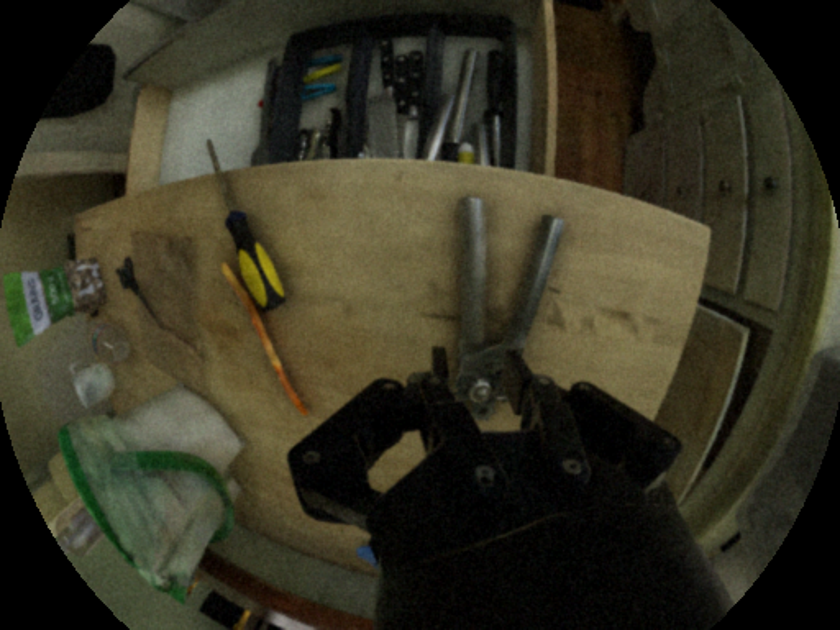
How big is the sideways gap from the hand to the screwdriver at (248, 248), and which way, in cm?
That's 17.6 cm to the left.
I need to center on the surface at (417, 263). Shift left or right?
I'm going with left.
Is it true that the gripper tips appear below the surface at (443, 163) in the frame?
Yes.
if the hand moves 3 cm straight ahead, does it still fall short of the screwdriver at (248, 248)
Yes
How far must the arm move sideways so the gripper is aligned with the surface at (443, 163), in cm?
Maybe 1.5 cm to the left.
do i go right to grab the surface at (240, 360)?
No
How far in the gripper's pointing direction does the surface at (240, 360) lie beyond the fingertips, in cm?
9.7 cm forward.
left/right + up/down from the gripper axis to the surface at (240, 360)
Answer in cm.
It's 23.1 cm to the left and 5.4 cm down in the gripper's frame.
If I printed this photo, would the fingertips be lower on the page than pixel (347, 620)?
No.
